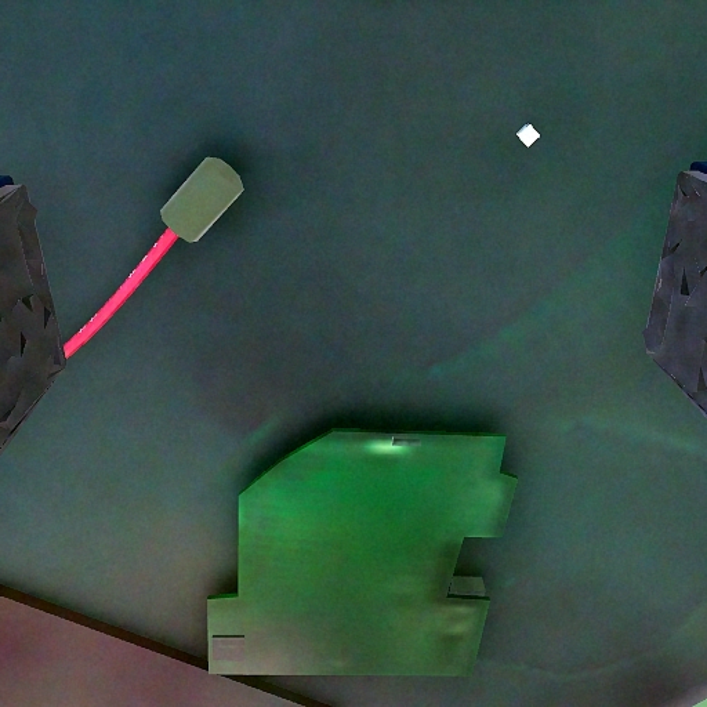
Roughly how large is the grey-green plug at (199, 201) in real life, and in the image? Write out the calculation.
Real size ≈ 1.5 cm
Edges: (173, 231), (230, 167)
Apparent size = √((230 − 173)² + (231 − 167)²) = 86 px
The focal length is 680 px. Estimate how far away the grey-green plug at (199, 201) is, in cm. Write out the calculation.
Depth = focal length × real size ÷ apparent size = 680 × 1.5 ÷ 86 = 11.9 cm
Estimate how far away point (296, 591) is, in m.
0.164
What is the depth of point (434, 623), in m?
0.172
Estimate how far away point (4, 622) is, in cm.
16.9
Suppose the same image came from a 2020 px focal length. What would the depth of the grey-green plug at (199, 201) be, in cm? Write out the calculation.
Depth = focal length × real size ÷ apparent size = 2020 × 1.5 ÷ 86 = 35.2 cm
